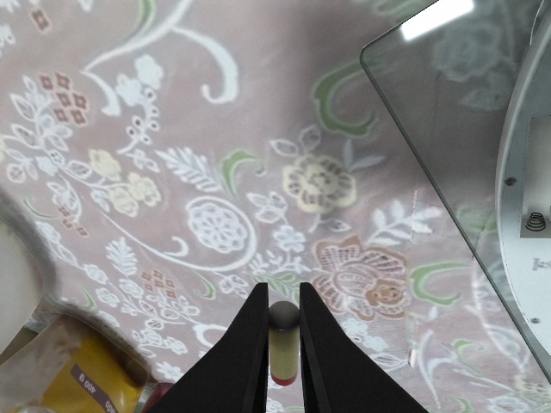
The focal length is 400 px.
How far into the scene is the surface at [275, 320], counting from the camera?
0.12 m
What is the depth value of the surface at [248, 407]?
0.07 m
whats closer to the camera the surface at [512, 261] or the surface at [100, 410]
the surface at [512, 261]
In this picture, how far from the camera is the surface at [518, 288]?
0.16 m
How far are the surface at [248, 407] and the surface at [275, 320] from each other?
0.05 m
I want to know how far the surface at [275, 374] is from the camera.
0.14 m
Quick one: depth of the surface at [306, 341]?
0.09 m
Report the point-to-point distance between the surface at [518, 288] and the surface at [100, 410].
0.31 m
